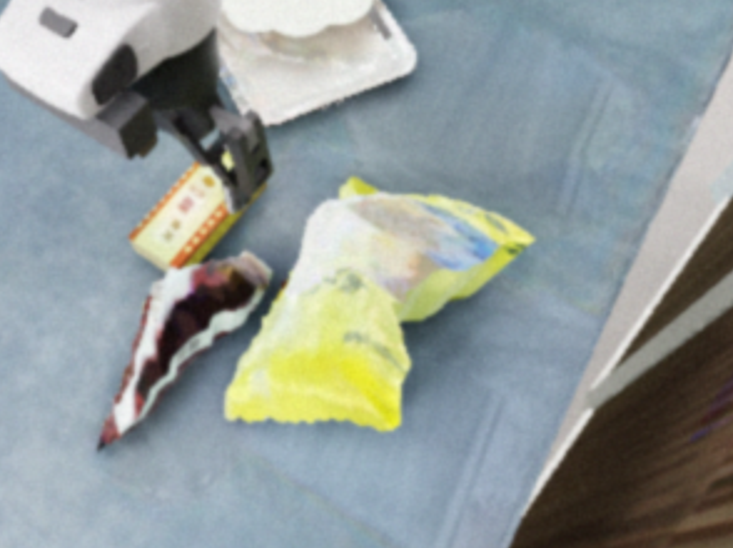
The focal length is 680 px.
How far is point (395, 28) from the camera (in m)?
0.661
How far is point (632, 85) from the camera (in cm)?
65.7
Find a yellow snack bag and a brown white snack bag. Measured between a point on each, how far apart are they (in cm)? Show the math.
Yellow snack bag: at (350, 307), depth ≈ 47.6 cm
Brown white snack bag: at (178, 340), depth ≈ 50.9 cm
Gap across the image ≈ 13.0 cm
Depth gap = 50.9 - 47.6 = 3.3 cm
Straight-line distance = sqrt(gap across the image^2 + depth gap^2) = sqrt(13.0^2 + 3.3^2) = 13.4 cm
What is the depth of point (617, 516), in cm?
68.6
